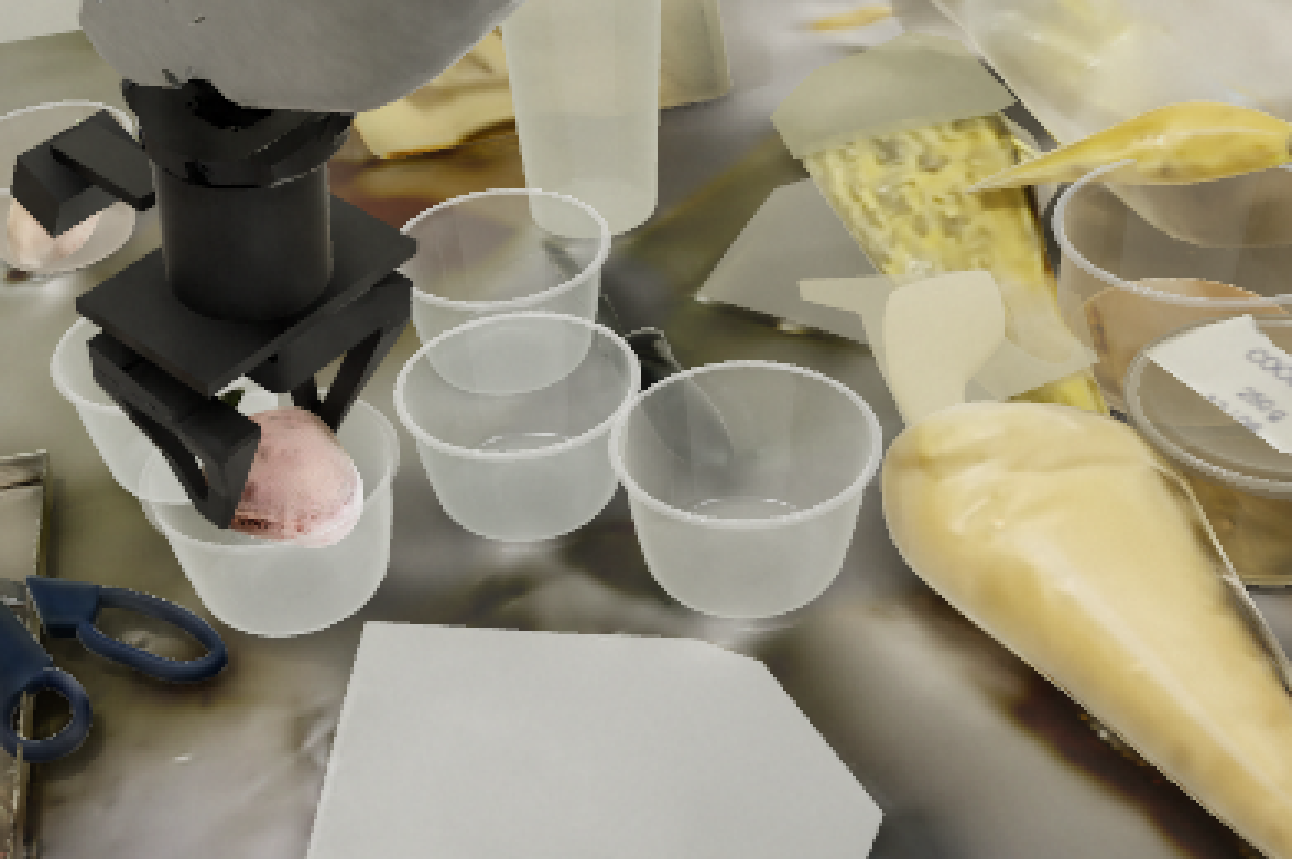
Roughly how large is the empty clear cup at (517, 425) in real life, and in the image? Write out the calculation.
Actual size ~ 9.4 cm
Edges: (426, 470), (640, 367)
Size in the image = sqrt((640 - 426)**2 + (470 - 367)**2) = 237 px
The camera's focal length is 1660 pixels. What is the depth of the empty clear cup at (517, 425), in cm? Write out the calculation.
Depth = focal length * actual size / size in the image = 1660 * 9.4 / 237 = 65.8 cm
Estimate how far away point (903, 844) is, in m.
0.54
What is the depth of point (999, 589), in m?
0.57
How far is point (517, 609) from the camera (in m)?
0.65
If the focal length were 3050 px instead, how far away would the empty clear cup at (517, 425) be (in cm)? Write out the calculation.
Depth = focal length * actual size / size in the image = 3050 * 9.4 / 237 = 121.0 cm
